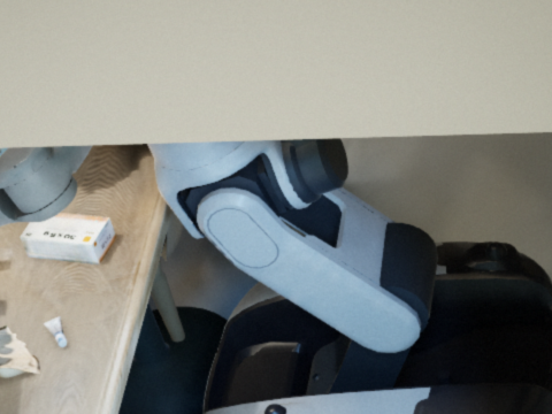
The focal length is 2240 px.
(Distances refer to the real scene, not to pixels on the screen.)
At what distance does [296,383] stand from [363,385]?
0.758ft

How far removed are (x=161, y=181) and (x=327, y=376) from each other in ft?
2.109

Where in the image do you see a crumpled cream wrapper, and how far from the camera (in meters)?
[9, 360], 4.074 meters

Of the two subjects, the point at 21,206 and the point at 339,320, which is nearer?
the point at 21,206

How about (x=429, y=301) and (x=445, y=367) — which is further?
(x=445, y=367)

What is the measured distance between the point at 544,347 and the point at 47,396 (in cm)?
105.4

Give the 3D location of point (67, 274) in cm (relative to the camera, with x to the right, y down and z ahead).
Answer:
(-39.7, 12.8, 425.2)

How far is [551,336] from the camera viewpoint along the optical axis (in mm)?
4489

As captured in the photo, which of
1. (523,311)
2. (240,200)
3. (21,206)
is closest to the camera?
(21,206)

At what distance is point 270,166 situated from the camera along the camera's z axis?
13.441 ft

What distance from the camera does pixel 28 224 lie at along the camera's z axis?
431.0 cm

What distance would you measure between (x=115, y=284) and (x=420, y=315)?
1.912 feet

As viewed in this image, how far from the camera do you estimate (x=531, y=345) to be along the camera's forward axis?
448.4cm

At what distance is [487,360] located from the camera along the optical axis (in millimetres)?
4486

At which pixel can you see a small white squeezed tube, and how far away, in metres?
[51, 324], 4.145 metres

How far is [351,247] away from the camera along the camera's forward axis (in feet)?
13.887

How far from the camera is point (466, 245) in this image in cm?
458.9

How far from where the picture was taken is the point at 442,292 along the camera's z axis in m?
4.523

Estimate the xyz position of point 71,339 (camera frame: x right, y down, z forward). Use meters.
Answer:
(-0.375, 0.244, 4.107)
